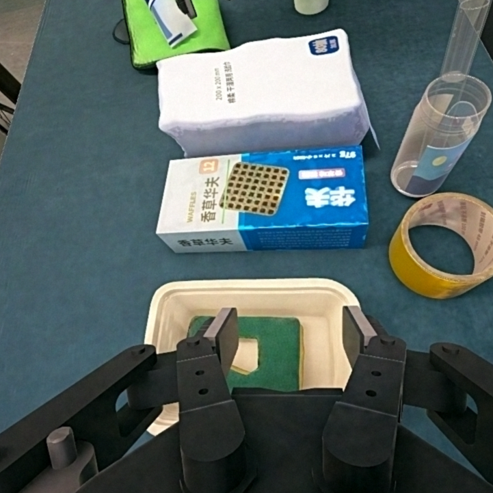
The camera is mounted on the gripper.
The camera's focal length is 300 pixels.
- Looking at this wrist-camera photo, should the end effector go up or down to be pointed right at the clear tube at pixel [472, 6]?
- up
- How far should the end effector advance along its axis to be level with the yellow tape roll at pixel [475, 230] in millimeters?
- 172 mm
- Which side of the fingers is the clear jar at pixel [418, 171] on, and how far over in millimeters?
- 126 mm right
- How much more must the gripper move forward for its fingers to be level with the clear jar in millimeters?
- 183 mm
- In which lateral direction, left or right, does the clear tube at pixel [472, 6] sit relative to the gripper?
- right
